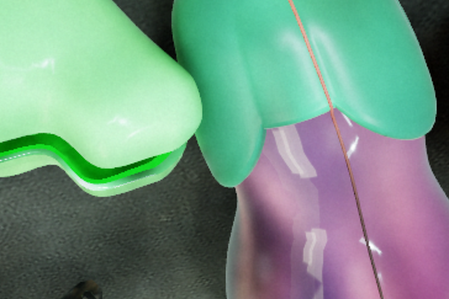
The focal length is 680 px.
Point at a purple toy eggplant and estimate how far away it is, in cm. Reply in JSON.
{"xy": [325, 54], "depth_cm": 7.2}
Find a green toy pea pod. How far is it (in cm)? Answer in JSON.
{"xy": [43, 25], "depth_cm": 7.2}
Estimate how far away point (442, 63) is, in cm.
10.4
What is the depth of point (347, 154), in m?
0.076
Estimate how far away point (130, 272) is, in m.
0.130
